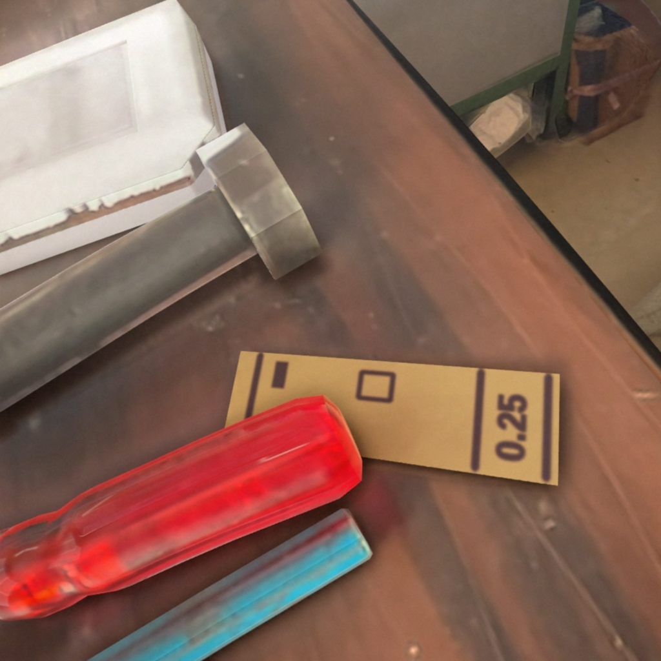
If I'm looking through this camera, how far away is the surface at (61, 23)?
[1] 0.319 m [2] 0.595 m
1
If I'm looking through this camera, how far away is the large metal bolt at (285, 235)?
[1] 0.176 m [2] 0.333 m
1
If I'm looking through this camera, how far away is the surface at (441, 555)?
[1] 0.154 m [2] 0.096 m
1
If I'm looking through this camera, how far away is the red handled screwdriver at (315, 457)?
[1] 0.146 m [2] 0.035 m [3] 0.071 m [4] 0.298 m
1
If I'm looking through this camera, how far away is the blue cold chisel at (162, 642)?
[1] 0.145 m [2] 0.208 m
1
